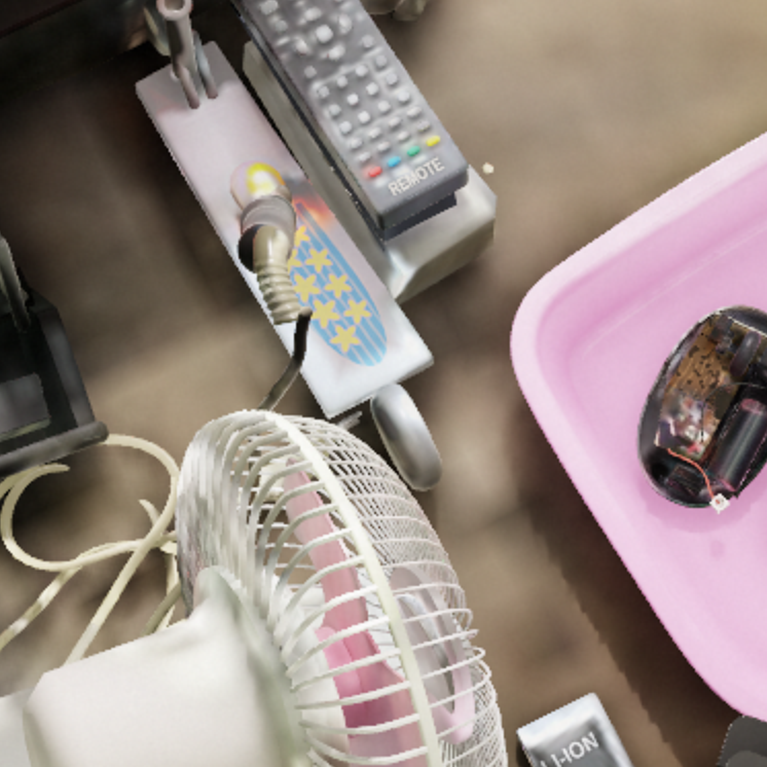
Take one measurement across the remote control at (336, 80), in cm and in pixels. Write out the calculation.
Actual size ≈ 4.5 cm
Endpoints: (298, 106), (388, 47)
Size in the image = sqrt((388 - 298)^2 + (106 - 47)^2) = 108 px
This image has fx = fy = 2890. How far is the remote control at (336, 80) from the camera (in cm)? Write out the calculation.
Distance from the camera = focal length * actual size / size in the image = 2890 * 4.5 / 108 = 120.4 cm
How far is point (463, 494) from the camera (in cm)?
121.6
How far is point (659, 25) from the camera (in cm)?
126.6
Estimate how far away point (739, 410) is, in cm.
120.3
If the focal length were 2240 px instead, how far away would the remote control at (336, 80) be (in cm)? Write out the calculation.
Distance from the camera = focal length * actual size / size in the image = 2240 * 4.5 / 108 = 93.3 cm
